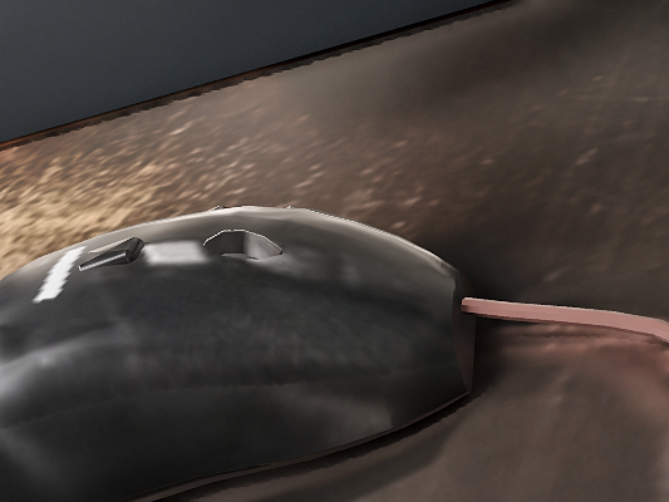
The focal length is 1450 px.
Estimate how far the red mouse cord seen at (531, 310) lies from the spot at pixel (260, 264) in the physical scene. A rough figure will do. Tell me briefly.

Looks like 0.05 meters.

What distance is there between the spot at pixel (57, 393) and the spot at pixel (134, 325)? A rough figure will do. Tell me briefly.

Roughly 0.02 meters in a straight line.

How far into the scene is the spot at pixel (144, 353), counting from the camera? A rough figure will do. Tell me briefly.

About 0.27 meters from the camera.

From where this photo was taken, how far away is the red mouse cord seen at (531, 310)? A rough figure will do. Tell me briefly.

0.27 meters.

